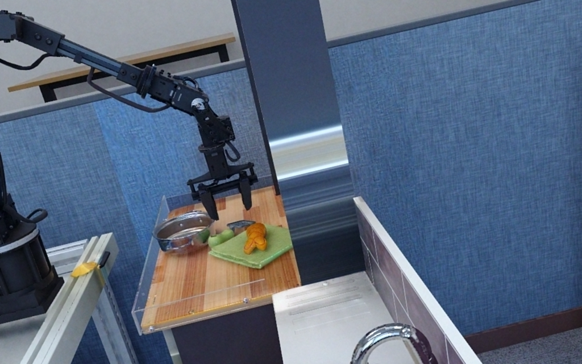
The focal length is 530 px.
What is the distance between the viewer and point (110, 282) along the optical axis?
1.133 metres

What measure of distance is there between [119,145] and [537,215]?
36.28 inches

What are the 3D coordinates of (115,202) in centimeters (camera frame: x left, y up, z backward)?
(35.7, -4.2, -108.0)

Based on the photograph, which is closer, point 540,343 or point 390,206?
point 390,206

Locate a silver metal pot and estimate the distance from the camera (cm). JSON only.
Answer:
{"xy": [191, 228], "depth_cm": 90.2}

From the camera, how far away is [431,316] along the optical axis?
39.9 cm

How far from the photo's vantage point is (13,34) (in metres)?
0.647

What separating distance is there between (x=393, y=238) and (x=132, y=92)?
628 millimetres

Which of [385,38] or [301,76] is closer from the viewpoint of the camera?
[301,76]

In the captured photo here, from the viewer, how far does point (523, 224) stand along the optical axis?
1209 millimetres

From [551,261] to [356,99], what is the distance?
2.024ft

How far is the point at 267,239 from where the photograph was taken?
793mm

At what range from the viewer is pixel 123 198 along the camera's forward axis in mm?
1079

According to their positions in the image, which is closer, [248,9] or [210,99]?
[248,9]

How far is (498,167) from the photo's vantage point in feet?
3.799

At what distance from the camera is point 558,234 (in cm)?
122.8

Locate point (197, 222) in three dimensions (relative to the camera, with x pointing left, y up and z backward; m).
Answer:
(0.157, -0.067, -0.898)

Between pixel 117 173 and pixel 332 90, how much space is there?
618 millimetres

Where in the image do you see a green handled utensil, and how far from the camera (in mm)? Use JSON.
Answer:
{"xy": [230, 233], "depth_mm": 835}
